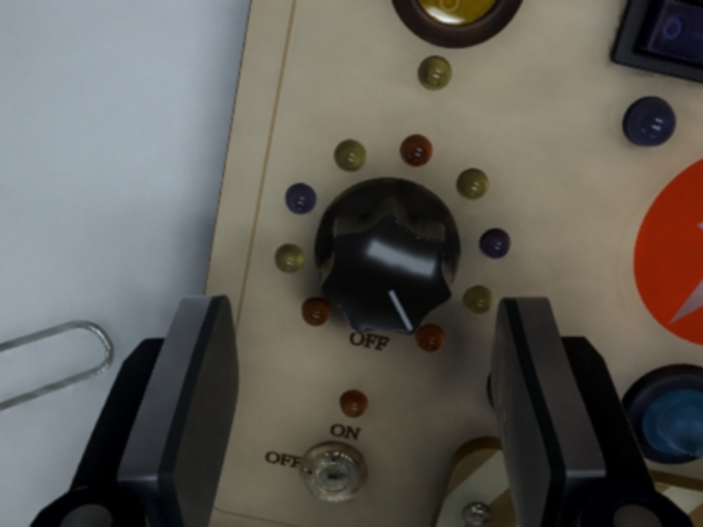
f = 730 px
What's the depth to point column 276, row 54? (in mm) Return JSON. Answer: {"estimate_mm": 125}
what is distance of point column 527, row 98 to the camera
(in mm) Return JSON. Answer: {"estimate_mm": 125}
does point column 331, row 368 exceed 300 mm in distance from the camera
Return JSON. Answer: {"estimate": false}
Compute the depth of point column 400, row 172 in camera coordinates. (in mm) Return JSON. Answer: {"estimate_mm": 131}
